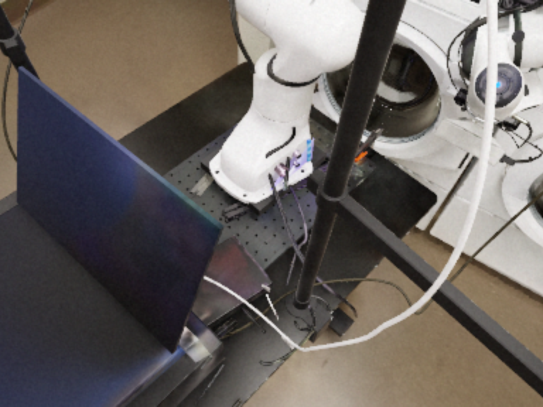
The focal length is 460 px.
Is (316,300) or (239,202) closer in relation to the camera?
(316,300)

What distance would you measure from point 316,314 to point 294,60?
1.448 feet

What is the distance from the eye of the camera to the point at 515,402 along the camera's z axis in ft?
4.904

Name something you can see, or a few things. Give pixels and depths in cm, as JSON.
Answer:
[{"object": "laptop", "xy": [125, 249], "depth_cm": 64.4}]

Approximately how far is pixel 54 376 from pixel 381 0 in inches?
24.94

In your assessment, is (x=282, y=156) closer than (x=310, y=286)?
No

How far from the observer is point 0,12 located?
631 mm

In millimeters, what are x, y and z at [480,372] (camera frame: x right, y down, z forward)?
(688, 558, 1540)

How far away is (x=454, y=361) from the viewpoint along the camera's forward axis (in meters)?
1.556

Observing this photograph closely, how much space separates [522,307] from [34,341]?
1608 millimetres

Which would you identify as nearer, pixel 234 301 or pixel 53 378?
pixel 53 378

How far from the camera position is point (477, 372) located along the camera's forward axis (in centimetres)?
154.0

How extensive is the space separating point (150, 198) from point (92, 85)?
6.060 ft

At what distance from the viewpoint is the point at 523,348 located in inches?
17.37

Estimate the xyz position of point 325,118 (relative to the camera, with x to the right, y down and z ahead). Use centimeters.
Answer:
(13.0, -20.6, 111.5)

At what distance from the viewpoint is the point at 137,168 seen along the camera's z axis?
56.5 cm

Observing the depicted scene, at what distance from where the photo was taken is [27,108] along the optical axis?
0.669 metres

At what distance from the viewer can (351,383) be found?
1.499 meters
